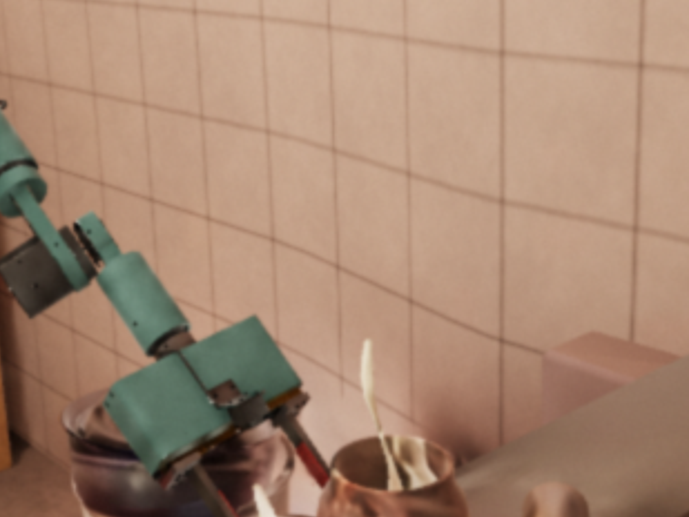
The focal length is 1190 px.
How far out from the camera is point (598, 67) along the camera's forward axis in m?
1.155

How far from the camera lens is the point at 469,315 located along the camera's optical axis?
136.3 centimetres

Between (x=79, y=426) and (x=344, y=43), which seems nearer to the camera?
(x=344, y=43)

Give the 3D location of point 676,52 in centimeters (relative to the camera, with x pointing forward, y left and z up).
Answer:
(109.4, -30.1, 18.8)

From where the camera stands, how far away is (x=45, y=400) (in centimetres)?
242.3

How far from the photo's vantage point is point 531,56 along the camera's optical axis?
120.6cm

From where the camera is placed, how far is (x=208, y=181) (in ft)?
5.893

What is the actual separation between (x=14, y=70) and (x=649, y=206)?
142.3 cm

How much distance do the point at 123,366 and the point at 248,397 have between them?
122.7 centimetres

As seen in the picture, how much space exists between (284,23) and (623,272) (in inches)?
23.91

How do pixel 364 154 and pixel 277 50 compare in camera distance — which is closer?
pixel 364 154

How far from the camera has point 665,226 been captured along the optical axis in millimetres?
1149

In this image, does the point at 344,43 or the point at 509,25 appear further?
the point at 344,43

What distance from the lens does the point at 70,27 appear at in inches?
78.95

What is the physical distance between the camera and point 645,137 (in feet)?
3.737

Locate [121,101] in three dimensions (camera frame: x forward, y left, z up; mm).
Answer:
(1934, 368, 259)

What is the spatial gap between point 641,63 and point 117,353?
1281 millimetres
